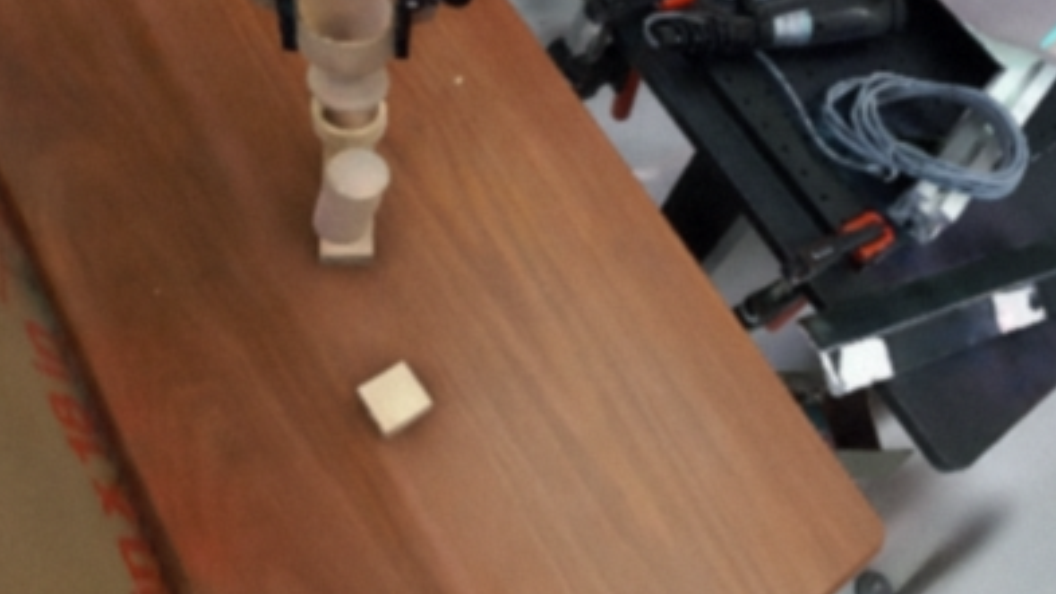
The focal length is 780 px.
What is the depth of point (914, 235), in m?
0.620
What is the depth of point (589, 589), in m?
0.419
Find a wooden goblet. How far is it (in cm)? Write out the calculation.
Position in the image: (326, 22)
Edge pixels: (298, 43), (394, 43)
Size in pixels = 394 - 298 = 96 px
Physical size ≈ 4.4 cm
Distance from the camera = focal length × physical size / size in pixels = 780 × 4.4 / 96 = 35.8 cm
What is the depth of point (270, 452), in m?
0.407
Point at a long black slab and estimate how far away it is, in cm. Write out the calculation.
Position in the image: (1043, 275)
Edge pixels: (943, 271), (969, 345)
Size in pixels = √((969 - 943)² + (345 - 271)²) = 78 px
Physical size ≈ 6.0 cm
Distance from the camera = focal length × physical size / size in pixels = 780 × 6.0 / 78 = 60.0 cm
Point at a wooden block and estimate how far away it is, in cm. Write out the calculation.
Position in the image: (390, 396)
Edge pixels: (378, 375), (410, 423)
Size in pixels = √((410 - 378)² + (423 - 375)²) = 58 px
Physical size ≈ 3.1 cm
Distance from the camera = focal length × physical size / size in pixels = 780 × 3.1 / 58 = 41.7 cm
